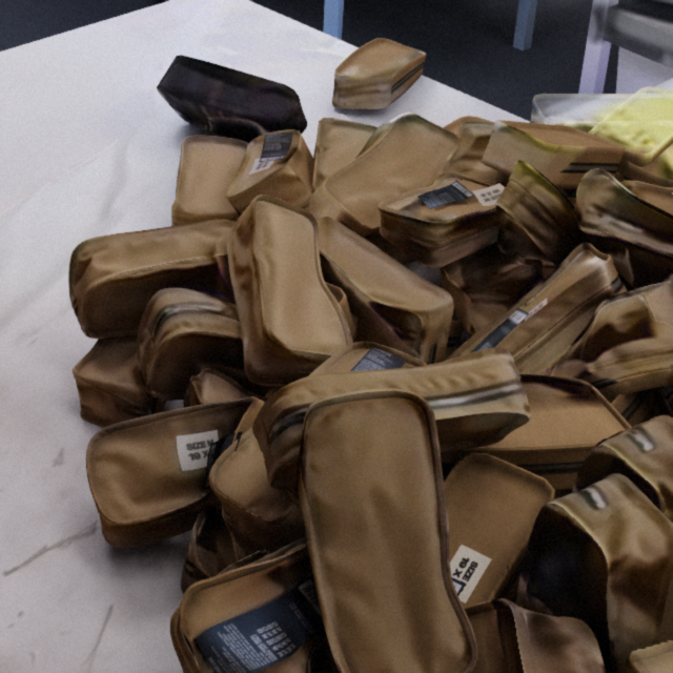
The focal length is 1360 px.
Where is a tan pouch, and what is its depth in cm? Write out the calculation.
Pixel: (371, 490)
Edge pixels: (309, 551), (448, 525)
Apparent size = sqrt((448 - 309)^2 + (551 - 525)^2) = 141 px
Actual size: about 9.2 cm
Depth = focal length * actual size / apparent size = 1360 * 9.2 / 141 = 88.7 cm
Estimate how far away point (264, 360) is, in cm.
112.5
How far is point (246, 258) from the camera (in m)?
1.19
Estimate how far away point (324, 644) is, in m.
0.89
